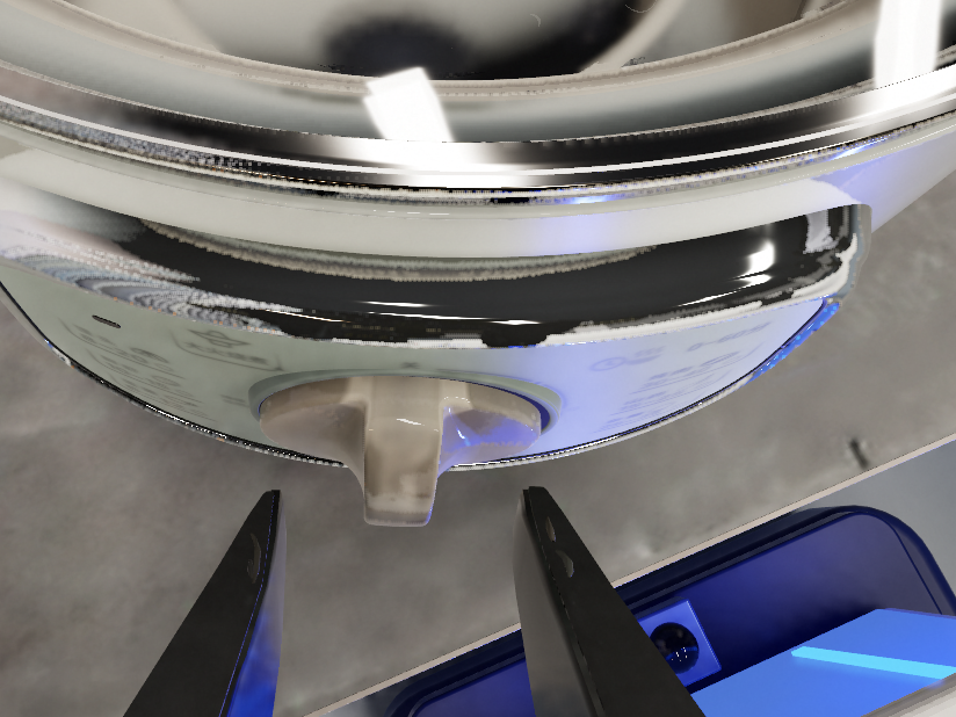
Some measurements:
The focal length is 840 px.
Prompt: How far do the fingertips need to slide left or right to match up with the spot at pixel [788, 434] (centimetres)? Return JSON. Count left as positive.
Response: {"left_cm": -9.8}

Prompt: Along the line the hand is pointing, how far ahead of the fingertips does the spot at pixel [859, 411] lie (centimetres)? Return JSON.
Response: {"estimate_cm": 7.4}

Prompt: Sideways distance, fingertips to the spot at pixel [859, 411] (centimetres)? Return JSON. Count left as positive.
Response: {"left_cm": -11.5}

